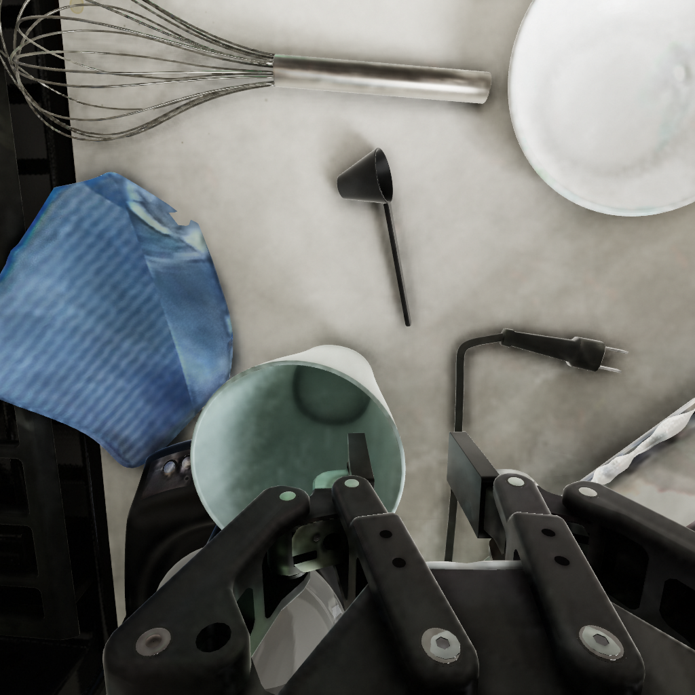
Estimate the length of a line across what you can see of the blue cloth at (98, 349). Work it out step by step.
True size ≈ 15.8 cm
Edge pixels: (56, 420), (175, 221)
Size in the image = √((175 − 56)² + (420 − 221)²) = 232 px
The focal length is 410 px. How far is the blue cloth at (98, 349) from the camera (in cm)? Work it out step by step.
Depth = focal length × true size ÷ size in the image = 410 × 15.8 ÷ 232 = 27.9 cm
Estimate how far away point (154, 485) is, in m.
0.28
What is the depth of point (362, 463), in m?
0.14
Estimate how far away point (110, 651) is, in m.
0.07
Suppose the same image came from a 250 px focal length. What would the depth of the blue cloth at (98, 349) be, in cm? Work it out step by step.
Depth = focal length × true size ÷ size in the image = 250 × 15.8 ÷ 232 = 17.0 cm
